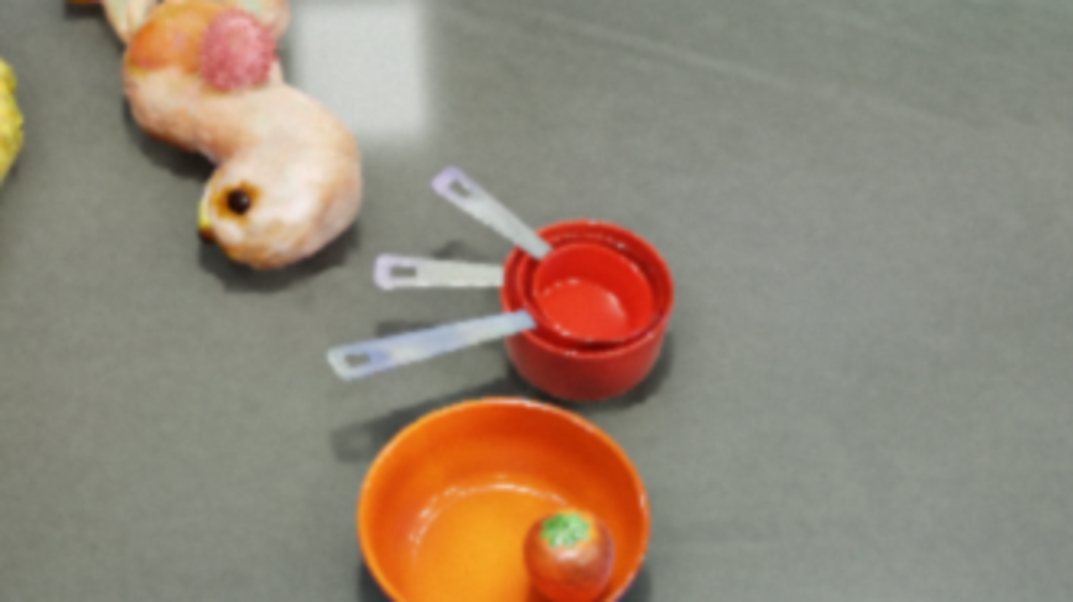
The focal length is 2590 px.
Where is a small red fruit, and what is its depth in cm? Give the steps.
Location: (567, 574)
Edges: (535, 520), (602, 588)
Size in pixels = sqrt((602 - 535)^2 + (588 - 520)^2) = 95 px
Real size: about 4.6 cm
Distance = focal length * real size / size in pixels = 2590 * 4.6 / 95 = 125.4 cm
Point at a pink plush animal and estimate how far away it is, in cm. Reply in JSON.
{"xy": [183, 79], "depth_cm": 137.3}
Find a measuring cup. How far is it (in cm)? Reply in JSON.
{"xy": [463, 333], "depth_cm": 130.4}
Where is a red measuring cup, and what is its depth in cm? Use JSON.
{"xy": [557, 362], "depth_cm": 132.6}
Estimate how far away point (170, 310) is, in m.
1.349
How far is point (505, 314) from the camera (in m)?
1.321
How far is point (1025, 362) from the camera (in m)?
1.422
